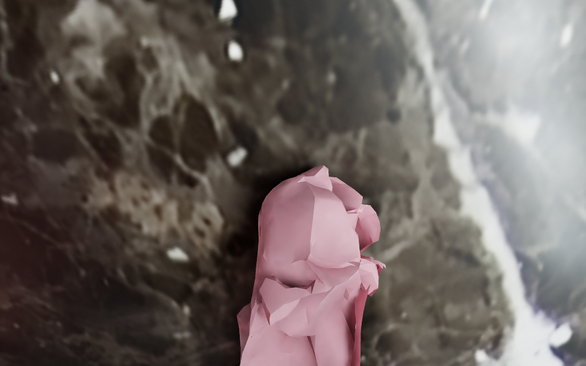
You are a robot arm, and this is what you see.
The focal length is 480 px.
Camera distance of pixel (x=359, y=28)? approximately 9.2 cm
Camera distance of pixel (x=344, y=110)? approximately 9.7 cm
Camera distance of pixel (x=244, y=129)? approximately 9.8 cm
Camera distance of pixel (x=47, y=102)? approximately 9.6 cm
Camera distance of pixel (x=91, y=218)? approximately 10.4 cm
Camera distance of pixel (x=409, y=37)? approximately 9.2 cm
